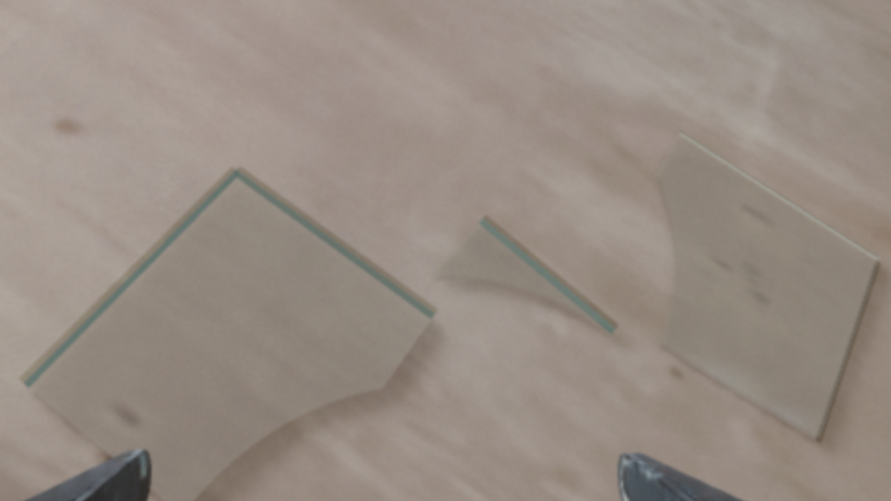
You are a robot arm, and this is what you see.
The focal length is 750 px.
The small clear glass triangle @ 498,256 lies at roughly 0.318 meters from the camera.
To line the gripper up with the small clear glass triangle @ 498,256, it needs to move 0.052 meters right.
